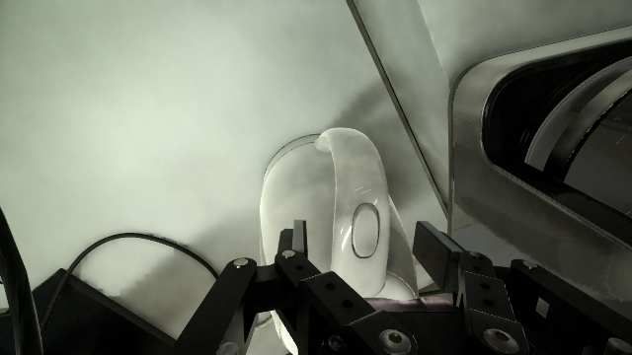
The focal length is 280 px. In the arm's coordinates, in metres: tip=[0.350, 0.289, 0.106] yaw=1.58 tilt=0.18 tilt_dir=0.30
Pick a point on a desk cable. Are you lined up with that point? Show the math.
Desk cable: pixel (181, 248)
Where the gripper would land: (355, 224)
Offset right in the image ≈ -0.202 m
Offset up in the image ≈ -0.186 m
Image right, in the arm's axes = (cos(yaw), sin(yaw)) = (cos(1.58), sin(1.58)) = (-0.009, 1.000)
Image up, in the arm's axes = (-sin(yaw), cos(yaw)) = (-1.000, -0.009)
Move = offset right × image right + offset up × image up = -0.202 × (-0.009, 1.000) + (-0.186) × (-1.000, -0.009) = (0.188, -0.200) m
Target = tip + move = (0.350, 0.289) + (0.188, -0.200) = (0.538, 0.089) m
Distance to move = √(0.188² + (-0.200)²) = 0.274 m
Lined up (within 0.02 m)? 0.274 ≥ 0.02, so no
